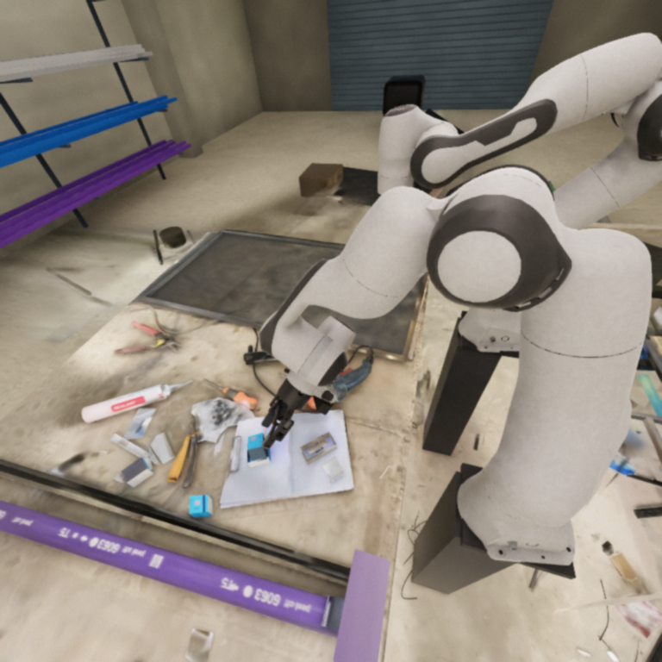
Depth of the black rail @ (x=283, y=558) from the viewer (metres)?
About 0.649 m

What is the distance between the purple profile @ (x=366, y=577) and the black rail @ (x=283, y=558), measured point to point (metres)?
About 0.544 m

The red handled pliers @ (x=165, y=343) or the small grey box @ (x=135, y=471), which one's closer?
The small grey box

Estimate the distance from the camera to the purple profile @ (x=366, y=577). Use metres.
About 0.215 m

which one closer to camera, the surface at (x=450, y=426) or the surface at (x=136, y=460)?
The surface at (x=136, y=460)

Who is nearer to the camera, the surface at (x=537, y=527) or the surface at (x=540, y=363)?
The surface at (x=540, y=363)

